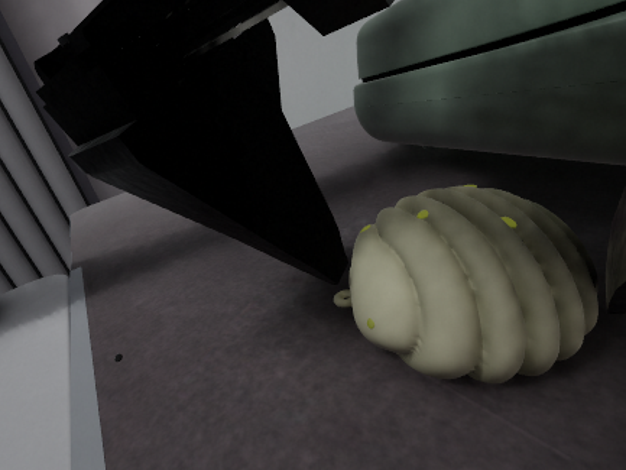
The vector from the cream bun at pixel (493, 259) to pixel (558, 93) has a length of 0.080 meters.
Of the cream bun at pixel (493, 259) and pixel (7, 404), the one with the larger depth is pixel (7, 404).
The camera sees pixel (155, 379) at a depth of 0.096 meters.
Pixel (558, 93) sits 0.122 meters from the camera.
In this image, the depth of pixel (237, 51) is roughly 0.089 meters.
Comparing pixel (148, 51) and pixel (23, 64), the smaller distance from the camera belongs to pixel (148, 51).
